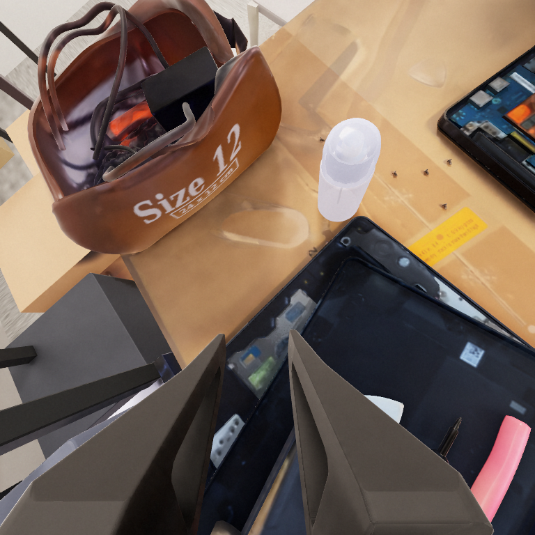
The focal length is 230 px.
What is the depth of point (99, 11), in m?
0.18
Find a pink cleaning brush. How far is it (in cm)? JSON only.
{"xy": [506, 446], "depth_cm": 15.5}
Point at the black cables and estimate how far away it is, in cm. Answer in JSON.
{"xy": [104, 108], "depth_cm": 22.7}
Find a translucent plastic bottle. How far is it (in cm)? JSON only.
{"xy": [343, 201], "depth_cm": 19.0}
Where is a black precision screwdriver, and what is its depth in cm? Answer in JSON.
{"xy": [447, 444], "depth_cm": 16.1}
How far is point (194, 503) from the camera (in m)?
0.07
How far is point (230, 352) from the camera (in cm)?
22.1
